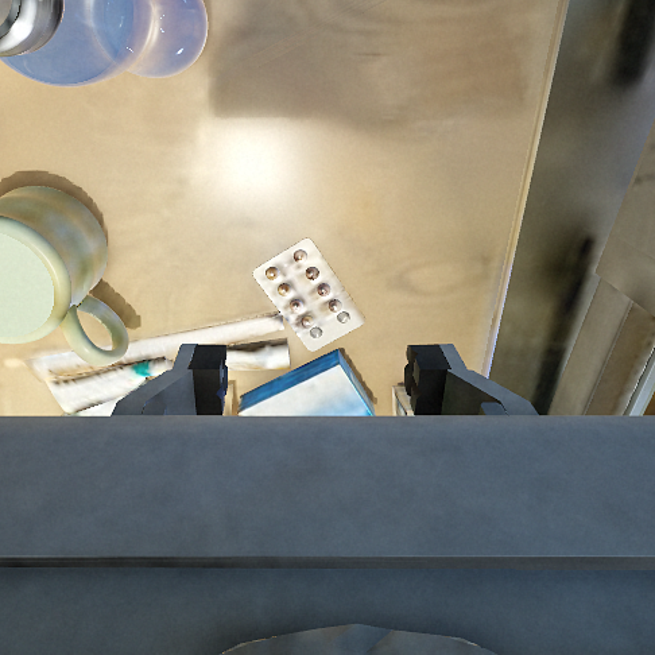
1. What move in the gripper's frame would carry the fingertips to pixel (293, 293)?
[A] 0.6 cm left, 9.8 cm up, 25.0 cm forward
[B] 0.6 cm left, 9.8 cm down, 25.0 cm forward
B
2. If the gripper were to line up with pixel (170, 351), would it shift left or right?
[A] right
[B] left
B
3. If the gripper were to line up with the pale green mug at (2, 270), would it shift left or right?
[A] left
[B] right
A
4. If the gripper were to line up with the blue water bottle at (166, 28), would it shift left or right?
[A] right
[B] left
B
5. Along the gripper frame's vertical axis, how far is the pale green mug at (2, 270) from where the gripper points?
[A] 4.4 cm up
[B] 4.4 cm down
B
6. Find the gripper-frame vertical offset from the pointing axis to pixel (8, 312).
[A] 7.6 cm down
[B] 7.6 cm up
A
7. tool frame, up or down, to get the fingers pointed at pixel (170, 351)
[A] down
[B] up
A
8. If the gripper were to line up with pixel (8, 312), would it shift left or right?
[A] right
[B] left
B
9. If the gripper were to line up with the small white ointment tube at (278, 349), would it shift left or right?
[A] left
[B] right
A
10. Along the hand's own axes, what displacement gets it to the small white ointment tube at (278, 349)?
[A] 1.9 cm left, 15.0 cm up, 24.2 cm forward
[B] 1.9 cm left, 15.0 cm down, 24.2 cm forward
B
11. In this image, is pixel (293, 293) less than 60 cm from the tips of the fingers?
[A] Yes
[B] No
A
